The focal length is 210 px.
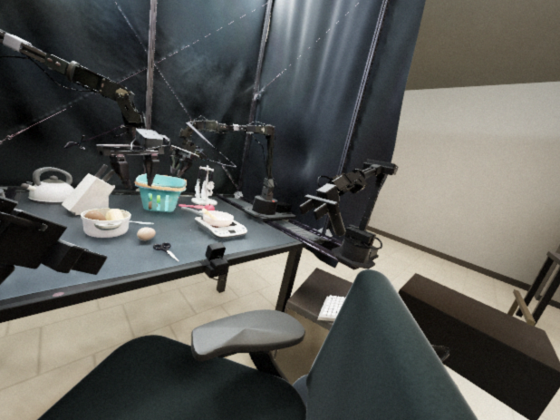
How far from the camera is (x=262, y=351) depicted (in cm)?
50.8

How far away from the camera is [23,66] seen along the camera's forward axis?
0.738 meters

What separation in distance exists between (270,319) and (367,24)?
1.186m

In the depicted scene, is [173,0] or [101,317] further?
[101,317]

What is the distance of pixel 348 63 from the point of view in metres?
0.958

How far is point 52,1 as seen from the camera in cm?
74.1

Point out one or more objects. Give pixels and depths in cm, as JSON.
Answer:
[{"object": "white kettle", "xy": [53, 190], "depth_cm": 75.7}, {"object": "white knife block", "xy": [97, 197], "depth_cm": 74.3}, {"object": "teal basket", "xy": [172, 184], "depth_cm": 107.4}]

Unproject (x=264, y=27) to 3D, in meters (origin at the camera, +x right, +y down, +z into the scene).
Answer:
(-0.095, -1.101, 1.289)

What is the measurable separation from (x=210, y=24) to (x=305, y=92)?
601 millimetres

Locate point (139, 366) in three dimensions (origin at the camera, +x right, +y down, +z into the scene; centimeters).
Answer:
(-33.6, 37.4, 49.9)

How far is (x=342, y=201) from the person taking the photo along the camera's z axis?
99.7 centimetres

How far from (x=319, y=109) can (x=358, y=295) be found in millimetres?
948

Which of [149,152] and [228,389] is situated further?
[149,152]

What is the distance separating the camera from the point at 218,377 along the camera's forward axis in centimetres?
51.4

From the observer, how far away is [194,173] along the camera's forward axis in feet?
4.190

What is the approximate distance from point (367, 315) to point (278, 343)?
0.821 ft

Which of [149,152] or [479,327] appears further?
[479,327]

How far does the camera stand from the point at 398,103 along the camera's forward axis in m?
0.844
